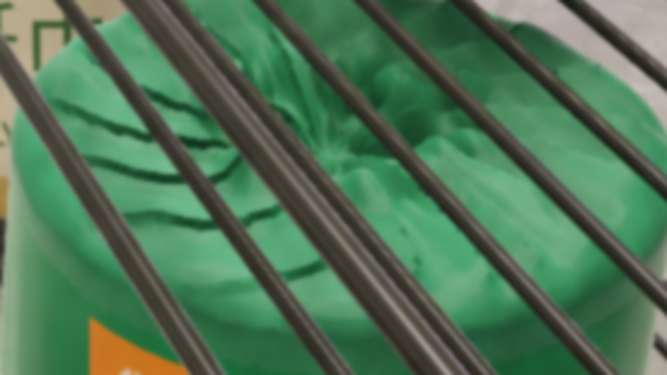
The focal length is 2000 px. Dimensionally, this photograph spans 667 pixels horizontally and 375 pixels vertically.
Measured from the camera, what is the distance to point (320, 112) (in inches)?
14.60

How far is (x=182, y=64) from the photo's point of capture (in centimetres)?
28.4

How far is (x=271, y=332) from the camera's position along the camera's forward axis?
1.014 ft

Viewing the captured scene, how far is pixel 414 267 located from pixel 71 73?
84mm

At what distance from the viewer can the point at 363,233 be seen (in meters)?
0.294

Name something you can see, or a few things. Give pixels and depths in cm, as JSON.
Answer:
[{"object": "black wire rack", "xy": [390, 296], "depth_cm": 23.7}]

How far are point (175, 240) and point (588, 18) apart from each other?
3.44 inches

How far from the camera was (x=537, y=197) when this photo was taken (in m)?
0.337

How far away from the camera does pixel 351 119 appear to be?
36.8cm

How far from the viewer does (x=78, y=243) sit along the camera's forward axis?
1.062 feet

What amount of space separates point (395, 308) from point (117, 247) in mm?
65

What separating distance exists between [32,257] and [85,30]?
40 mm

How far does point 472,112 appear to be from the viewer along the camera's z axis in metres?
0.326

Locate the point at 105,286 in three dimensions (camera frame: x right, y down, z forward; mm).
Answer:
(-37, 16, 320)

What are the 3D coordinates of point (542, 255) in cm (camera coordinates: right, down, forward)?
(3.3, 1.1, 32.4)
